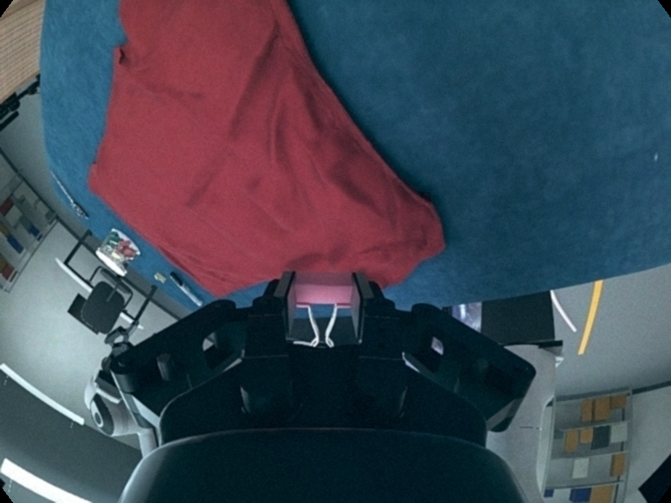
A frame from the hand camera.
How far would I have to move to get from point (346, 258) to the pink binder clip @ (342, 286) in a straight line? Round it.
I'd say 0.17 m.

Where along the depth axis is point (121, 106), counting from the camera? Round it.
Point (121, 106) sits about 0.24 m away.

Has the pink binder clip @ (342, 286) got more than 0.4 m of space between it and the camera? True or false?
False.

